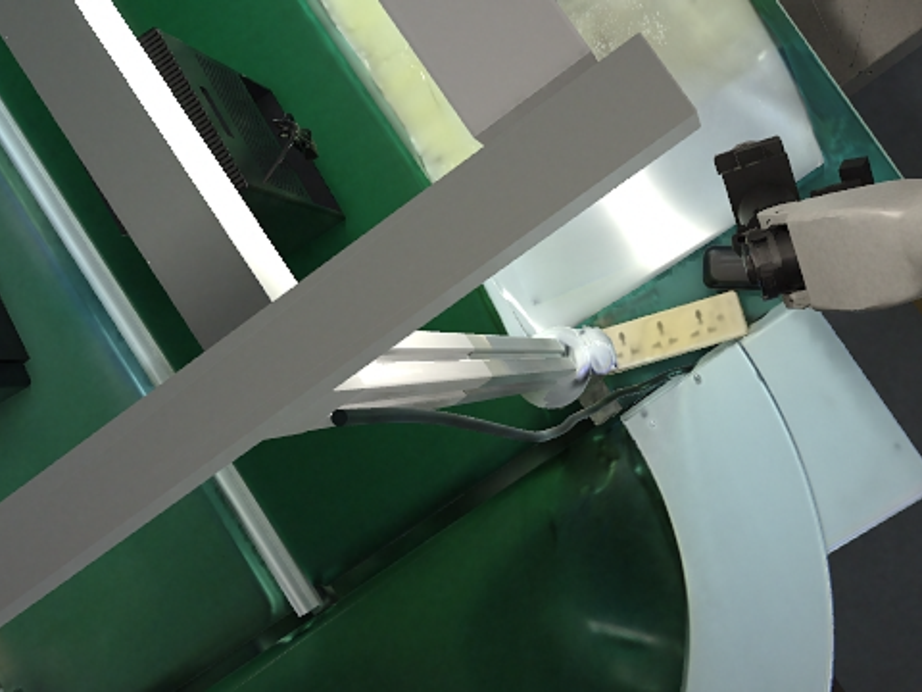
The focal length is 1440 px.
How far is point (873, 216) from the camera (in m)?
1.16
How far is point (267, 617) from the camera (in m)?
1.81
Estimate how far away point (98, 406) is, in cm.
186.0
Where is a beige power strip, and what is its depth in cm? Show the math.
Location: (684, 320)
Opposite edges: (664, 309), (678, 355)
Size in pixels = sqrt((678 - 664)^2 + (355 - 309)^2) = 48 px
Physical size: about 5.4 cm
Depth = focal length * physical size / size in pixels = 1440 * 5.4 / 48 = 162.0 cm
